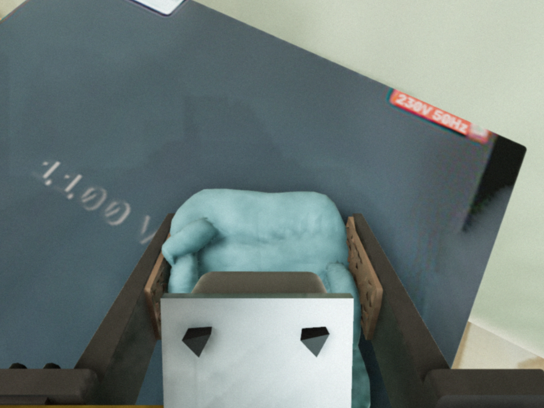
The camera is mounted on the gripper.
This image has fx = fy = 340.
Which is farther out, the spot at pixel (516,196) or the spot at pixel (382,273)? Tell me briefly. The spot at pixel (516,196) is the more distant one.
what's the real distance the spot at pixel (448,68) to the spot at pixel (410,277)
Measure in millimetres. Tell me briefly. Straight line: 183 millimeters.
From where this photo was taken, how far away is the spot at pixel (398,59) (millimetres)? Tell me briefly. 275 millimeters, roughly.
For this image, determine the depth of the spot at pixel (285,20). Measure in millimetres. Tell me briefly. I'd estimate 294 millimeters.
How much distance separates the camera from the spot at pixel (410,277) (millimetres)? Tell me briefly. Close to 167 millimeters.
